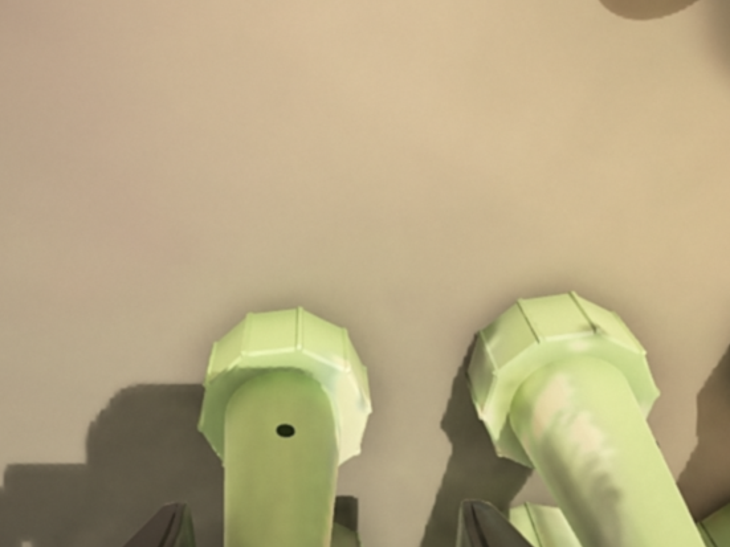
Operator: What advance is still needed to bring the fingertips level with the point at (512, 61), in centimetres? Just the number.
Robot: 5.4
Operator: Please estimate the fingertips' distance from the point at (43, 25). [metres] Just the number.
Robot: 0.091
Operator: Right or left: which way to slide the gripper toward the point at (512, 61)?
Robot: right
